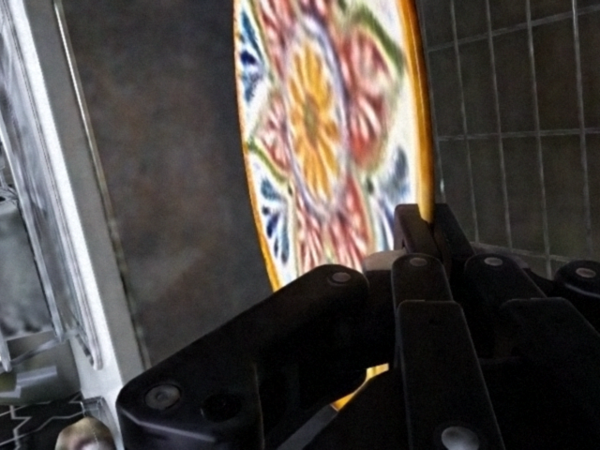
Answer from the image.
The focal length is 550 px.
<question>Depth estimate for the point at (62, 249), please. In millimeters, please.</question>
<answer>562 millimeters</answer>
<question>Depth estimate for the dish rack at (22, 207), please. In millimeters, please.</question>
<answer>556 millimeters</answer>
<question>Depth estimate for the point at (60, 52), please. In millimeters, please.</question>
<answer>406 millimeters</answer>
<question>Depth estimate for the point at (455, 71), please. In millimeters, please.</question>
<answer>387 millimeters</answer>
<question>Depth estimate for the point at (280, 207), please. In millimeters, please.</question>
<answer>367 millimeters</answer>
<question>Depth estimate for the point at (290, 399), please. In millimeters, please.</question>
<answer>110 millimeters</answer>
